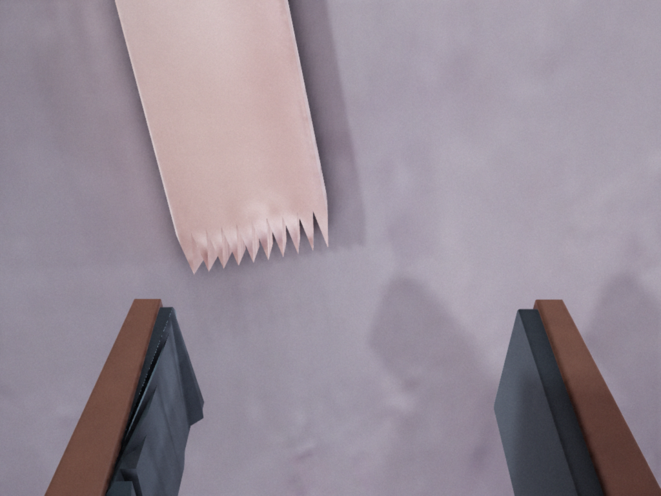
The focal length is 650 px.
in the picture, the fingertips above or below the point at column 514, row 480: above
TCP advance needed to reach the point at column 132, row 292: 6.4 centimetres
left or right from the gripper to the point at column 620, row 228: right
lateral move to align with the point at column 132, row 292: 6.0 centimetres left
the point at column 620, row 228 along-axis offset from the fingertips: 7.4 centimetres
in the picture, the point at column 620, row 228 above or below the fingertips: above
